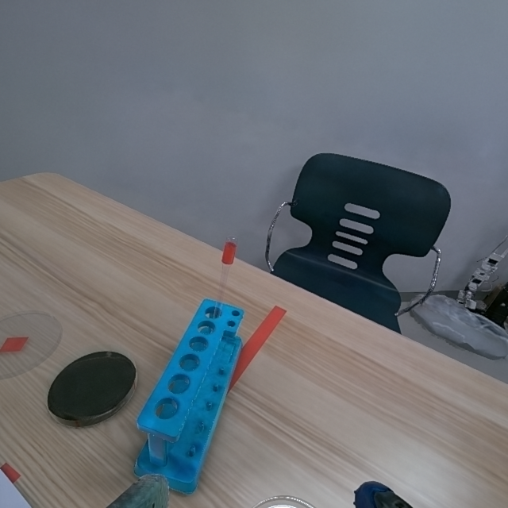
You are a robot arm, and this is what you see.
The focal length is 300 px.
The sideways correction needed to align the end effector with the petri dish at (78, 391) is 18.7 cm to the left.
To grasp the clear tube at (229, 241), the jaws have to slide left.
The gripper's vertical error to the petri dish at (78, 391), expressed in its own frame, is 11.1 cm down.
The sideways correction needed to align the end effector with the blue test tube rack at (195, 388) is 5.4 cm to the left.
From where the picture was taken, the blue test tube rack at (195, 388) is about 25.8 cm away.
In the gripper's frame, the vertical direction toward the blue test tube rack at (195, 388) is down.
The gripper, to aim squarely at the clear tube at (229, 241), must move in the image up.
